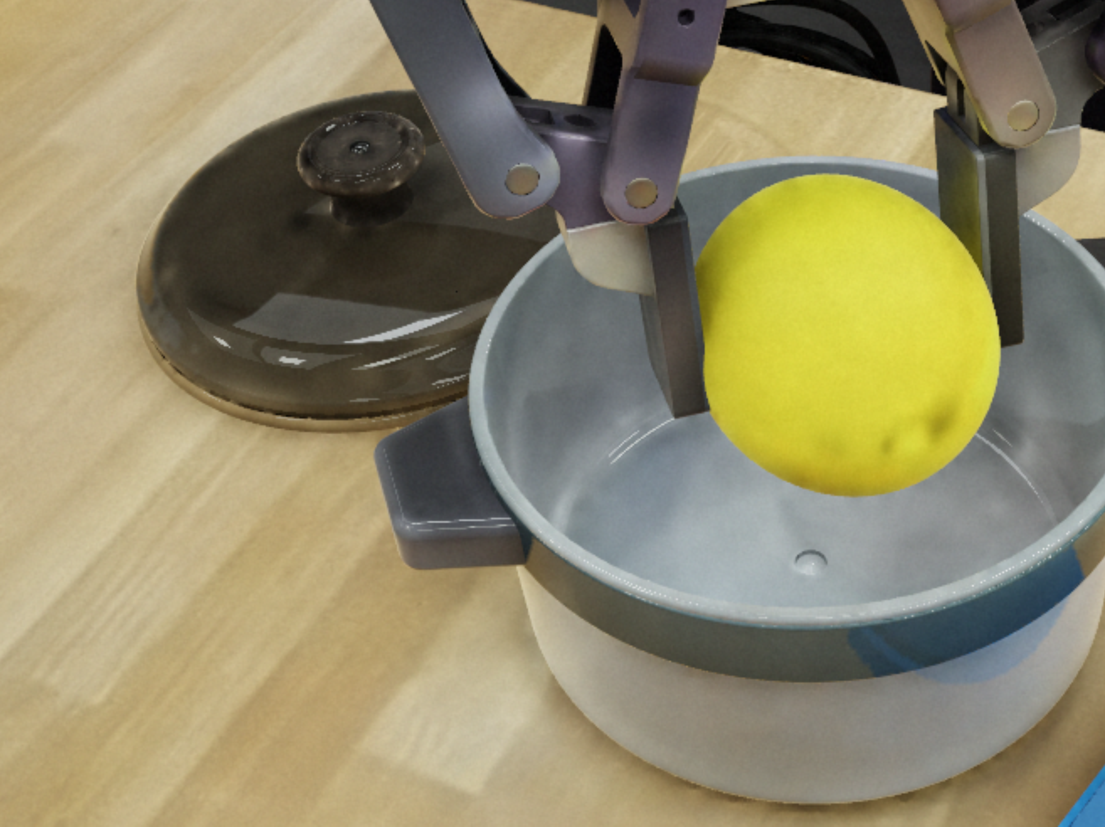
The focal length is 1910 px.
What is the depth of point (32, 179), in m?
0.522
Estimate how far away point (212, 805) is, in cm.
36.2
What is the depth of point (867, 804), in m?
0.350
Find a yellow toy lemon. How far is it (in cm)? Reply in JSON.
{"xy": [836, 405], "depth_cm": 29.8}
